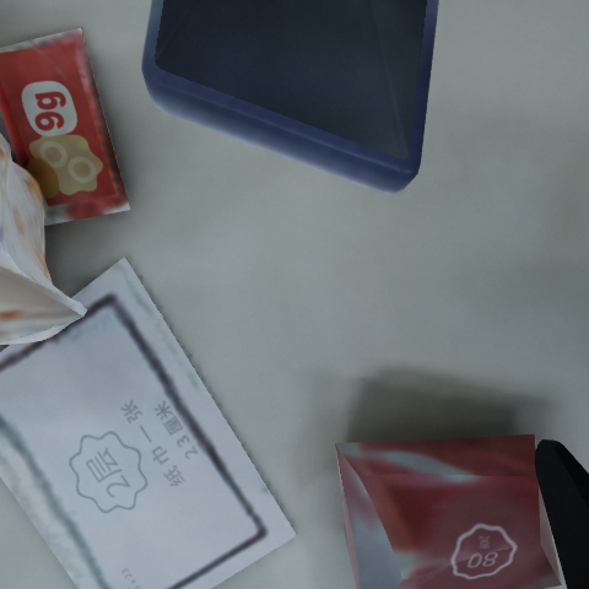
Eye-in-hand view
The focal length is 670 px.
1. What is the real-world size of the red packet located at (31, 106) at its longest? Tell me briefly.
Maybe 8.5 centimetres.
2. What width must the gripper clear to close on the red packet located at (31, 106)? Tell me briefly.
Probably around 4.7 centimetres.
